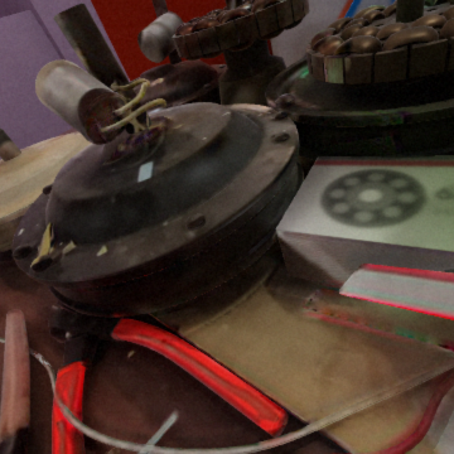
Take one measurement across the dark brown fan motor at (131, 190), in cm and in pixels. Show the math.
True size ≈ 14.6 cm
Endpoints: (69, 307), (177, 106)
Size in the image = √((177 − 69)² + (307 − 106)²) = 228 px
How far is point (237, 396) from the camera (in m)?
0.115
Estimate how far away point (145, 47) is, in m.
0.319
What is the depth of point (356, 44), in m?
0.158
